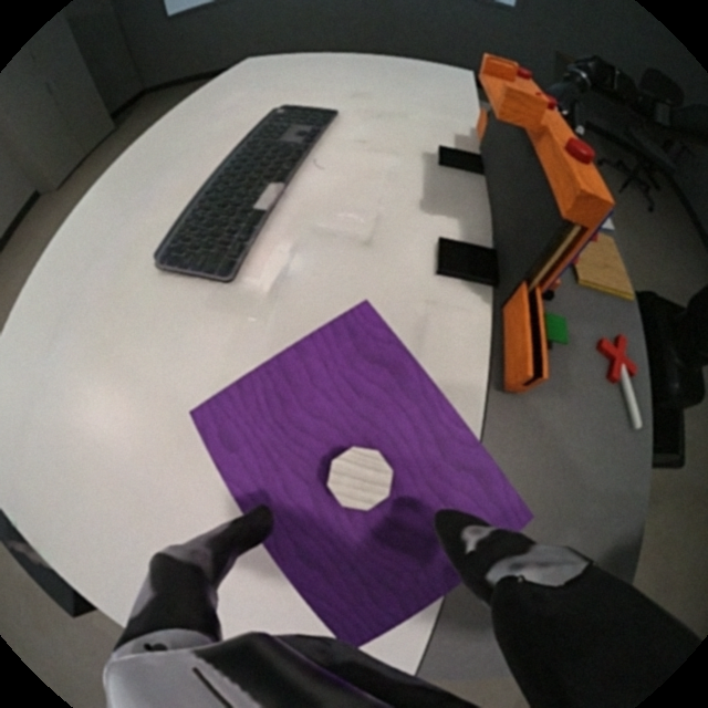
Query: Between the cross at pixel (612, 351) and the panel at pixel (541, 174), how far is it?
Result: 0.215m
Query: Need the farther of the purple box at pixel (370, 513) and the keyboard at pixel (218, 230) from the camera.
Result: The keyboard
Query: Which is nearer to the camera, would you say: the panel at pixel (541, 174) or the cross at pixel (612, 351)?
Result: The panel
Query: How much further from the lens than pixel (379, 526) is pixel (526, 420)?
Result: 0.141m
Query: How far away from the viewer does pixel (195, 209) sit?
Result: 0.341m
